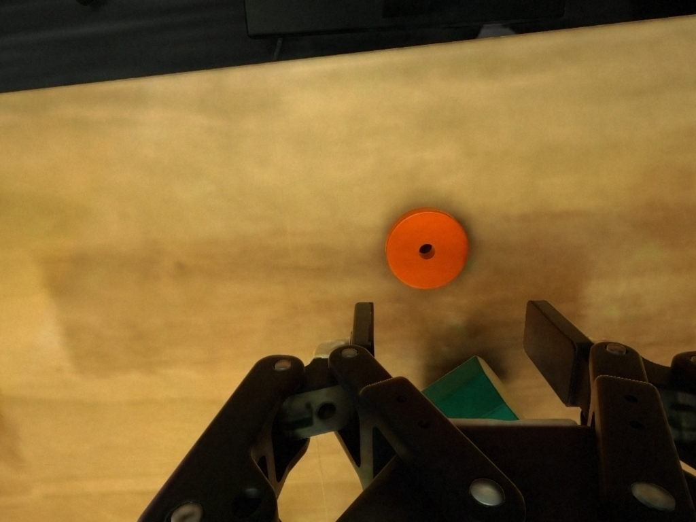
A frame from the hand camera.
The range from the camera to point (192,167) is 19.1 cm.
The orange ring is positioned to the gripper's left.
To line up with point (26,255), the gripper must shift left.
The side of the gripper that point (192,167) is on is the left.
